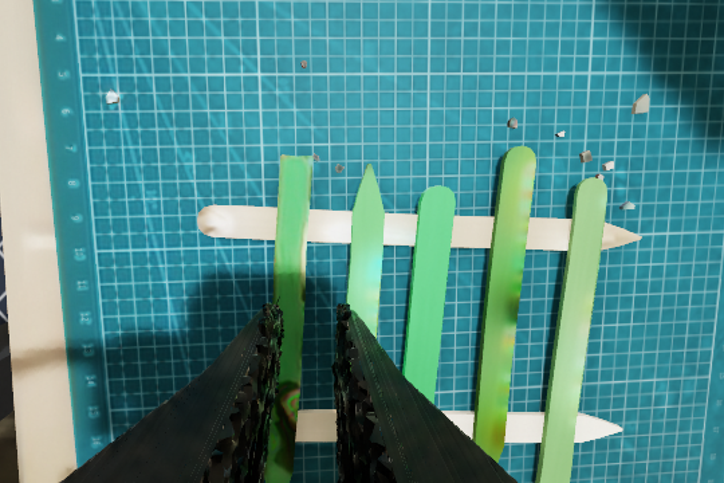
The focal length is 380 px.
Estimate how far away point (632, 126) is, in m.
0.117
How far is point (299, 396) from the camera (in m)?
0.120
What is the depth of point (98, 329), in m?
0.114
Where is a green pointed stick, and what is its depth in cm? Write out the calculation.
Pixel: (361, 260)
Edge pixels: (349, 249), (383, 251)
Size in pixels = √((383 − 349)² + (251 − 249)²) = 34 px
True size ≈ 1.0 cm
Depth = focal length × true size ÷ size in pixels = 380 × 1.0 ÷ 34 = 11.2 cm
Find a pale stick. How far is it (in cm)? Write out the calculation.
Pixel: (208, 219)
Edge pixels: (197, 220), (276, 223)
Size in pixels = √((276 − 197)² + (223 − 220)²) = 79 px
True size ≈ 2.3 cm
Depth = focal length × true size ÷ size in pixels = 380 × 2.3 ÷ 79 = 11.1 cm
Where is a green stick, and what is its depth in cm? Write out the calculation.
Pixel: (495, 348)
Edge pixels: (484, 301), (518, 305)
Size in pixels = √((518 − 484)² + (305 − 301)²) = 34 px
True size ≈ 1.1 cm
Depth = focal length × true size ÷ size in pixels = 380 × 1.1 ÷ 34 = 12.3 cm
